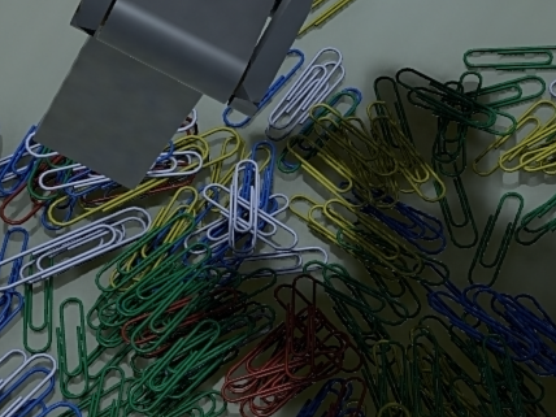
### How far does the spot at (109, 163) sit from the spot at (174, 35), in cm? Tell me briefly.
8.5 cm

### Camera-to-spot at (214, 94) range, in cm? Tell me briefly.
About 33.4 cm.

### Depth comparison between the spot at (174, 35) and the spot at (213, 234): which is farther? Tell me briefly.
I think the spot at (213, 234).

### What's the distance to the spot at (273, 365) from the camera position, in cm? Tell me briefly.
Roughly 55.5 cm.

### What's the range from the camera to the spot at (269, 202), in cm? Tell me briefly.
Looks like 59.0 cm.

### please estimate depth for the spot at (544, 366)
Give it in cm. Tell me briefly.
Roughly 55.1 cm.

